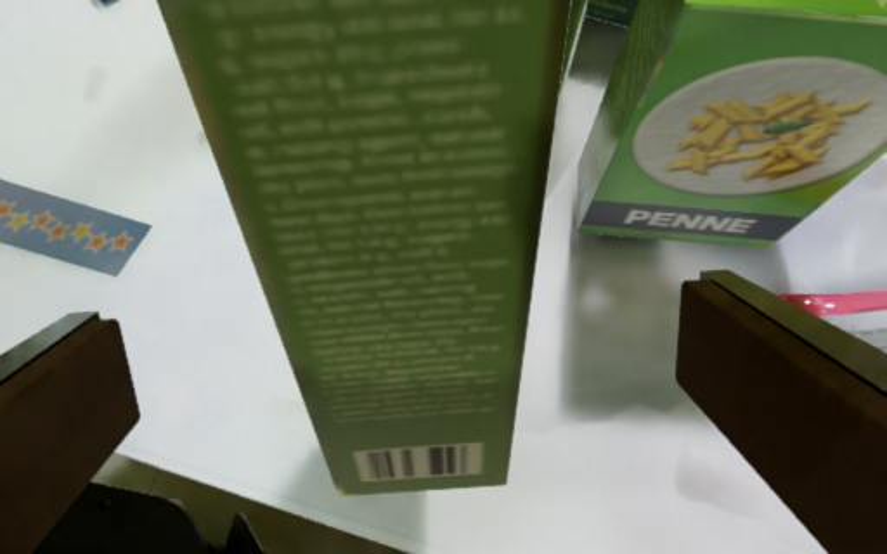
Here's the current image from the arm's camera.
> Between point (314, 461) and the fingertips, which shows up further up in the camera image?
The fingertips.
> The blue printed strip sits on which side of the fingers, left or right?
Left.
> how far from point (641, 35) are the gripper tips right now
174 mm.
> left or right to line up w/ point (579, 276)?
Right.
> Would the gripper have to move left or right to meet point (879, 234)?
Right.
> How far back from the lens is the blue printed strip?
302 mm.
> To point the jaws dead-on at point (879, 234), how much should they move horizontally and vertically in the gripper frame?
Right 231 mm, then down 37 mm.
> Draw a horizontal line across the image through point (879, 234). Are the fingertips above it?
No.
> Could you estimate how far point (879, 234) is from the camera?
303 mm.
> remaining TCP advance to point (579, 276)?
203 mm.
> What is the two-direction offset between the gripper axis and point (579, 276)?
Right 80 mm, then down 54 mm.
